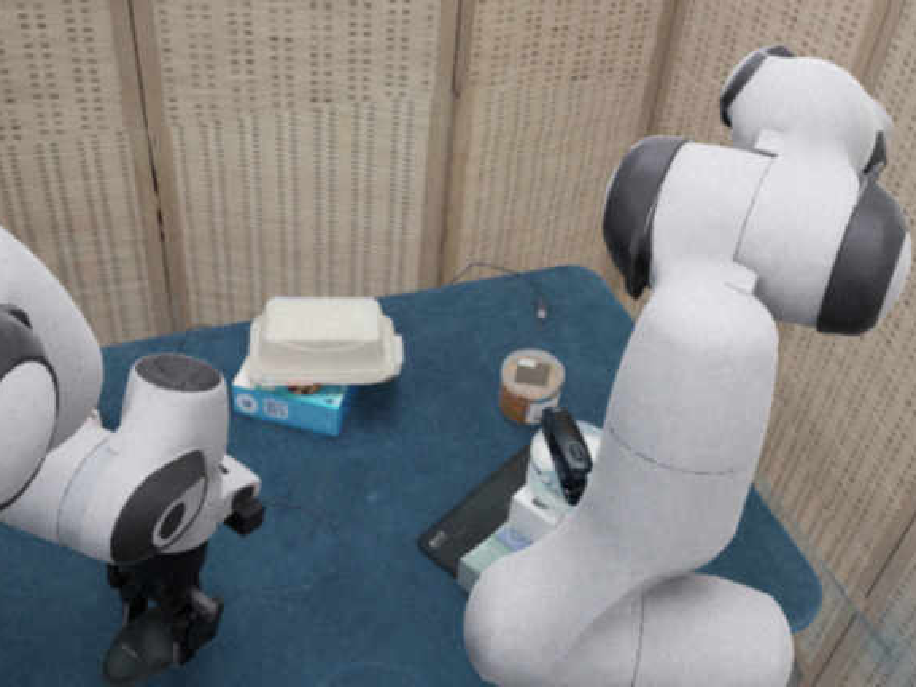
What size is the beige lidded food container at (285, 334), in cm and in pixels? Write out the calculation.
Physical size ≈ 19.4 cm
Opposite edges: (249, 341), (401, 341)
Apparent size = 401 - 249 = 152 px
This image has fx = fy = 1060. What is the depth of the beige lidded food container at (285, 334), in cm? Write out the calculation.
Depth = focal length · physical size / apparent size = 1060 · 19.4 / 152 = 135.3 cm
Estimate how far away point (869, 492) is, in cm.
179.1
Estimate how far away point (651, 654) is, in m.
0.772
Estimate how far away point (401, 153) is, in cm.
190.8
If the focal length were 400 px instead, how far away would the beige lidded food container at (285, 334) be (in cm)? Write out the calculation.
Depth = focal length · physical size / apparent size = 400 · 19.4 / 152 = 51.1 cm
